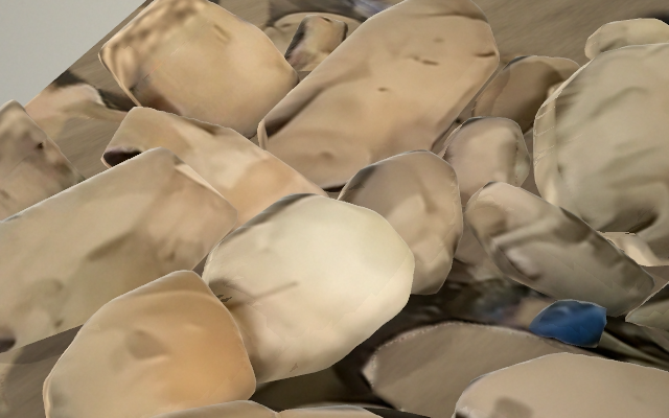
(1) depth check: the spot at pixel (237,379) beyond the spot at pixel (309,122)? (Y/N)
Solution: N.
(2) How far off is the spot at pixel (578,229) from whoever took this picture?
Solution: 442 millimeters.
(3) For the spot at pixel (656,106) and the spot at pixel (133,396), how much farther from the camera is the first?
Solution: 65 millimeters.
